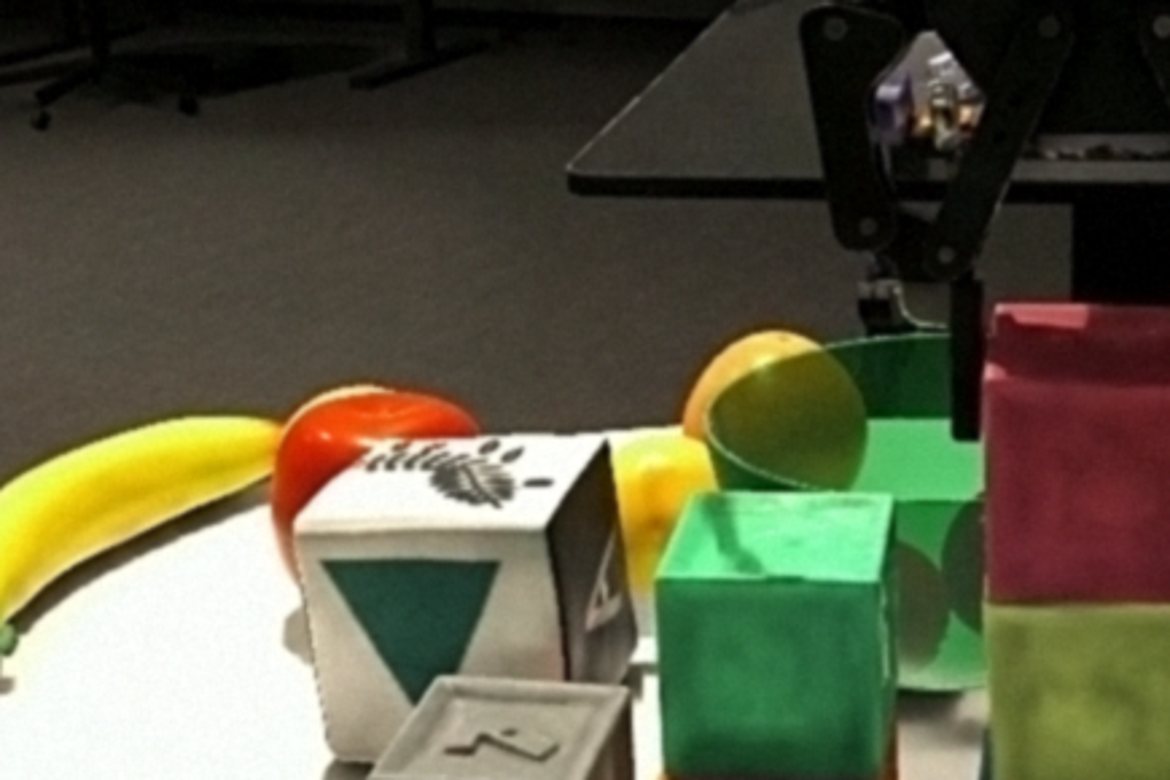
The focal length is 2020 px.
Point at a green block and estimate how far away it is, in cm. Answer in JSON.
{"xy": [738, 638], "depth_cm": 48.4}
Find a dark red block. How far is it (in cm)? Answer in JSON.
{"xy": [1128, 528], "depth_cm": 45.7}
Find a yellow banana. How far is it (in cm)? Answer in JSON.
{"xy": [1, 544], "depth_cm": 69.3}
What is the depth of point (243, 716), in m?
0.636
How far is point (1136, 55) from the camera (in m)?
0.460
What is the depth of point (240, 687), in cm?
65.5
